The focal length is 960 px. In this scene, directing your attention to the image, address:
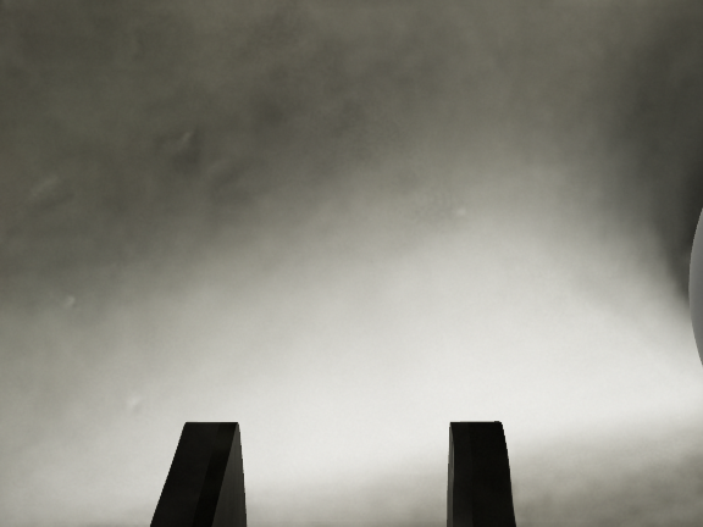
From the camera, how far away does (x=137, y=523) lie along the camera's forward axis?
0.244m

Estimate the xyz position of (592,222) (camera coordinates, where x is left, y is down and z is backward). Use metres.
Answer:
(-0.060, -0.010, -0.237)

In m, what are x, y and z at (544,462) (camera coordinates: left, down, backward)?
(-0.051, 0.053, -0.251)

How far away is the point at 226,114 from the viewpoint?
0.737ft

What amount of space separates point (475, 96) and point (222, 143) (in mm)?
61

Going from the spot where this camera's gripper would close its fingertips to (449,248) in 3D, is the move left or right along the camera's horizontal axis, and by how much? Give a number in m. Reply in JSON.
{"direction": "right", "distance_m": 0.025}

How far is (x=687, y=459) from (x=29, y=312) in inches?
6.82

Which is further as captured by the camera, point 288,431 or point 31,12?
point 288,431

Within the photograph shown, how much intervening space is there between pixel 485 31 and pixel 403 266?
0.196ft

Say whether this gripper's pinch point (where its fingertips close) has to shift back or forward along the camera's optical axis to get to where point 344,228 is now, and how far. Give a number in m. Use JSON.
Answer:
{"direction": "forward", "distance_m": 0.096}

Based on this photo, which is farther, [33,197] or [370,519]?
[370,519]

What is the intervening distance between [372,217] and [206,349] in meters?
0.052

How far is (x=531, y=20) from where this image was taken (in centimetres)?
22.6

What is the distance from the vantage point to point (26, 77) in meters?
0.219

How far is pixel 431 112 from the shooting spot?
22.8 centimetres

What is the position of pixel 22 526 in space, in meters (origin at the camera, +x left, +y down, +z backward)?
(0.082, 0.066, -0.241)

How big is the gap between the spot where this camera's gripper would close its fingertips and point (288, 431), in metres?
0.107

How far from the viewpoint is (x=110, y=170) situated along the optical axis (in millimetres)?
225

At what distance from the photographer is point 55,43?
0.716ft

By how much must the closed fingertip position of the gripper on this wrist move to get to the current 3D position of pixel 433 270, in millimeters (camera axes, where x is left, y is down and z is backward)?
(-21, -29, -100)

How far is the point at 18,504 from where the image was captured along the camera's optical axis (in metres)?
0.240

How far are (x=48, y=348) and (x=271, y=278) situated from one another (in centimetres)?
5.6

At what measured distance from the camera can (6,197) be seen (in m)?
0.224

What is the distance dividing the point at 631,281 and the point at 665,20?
65 millimetres
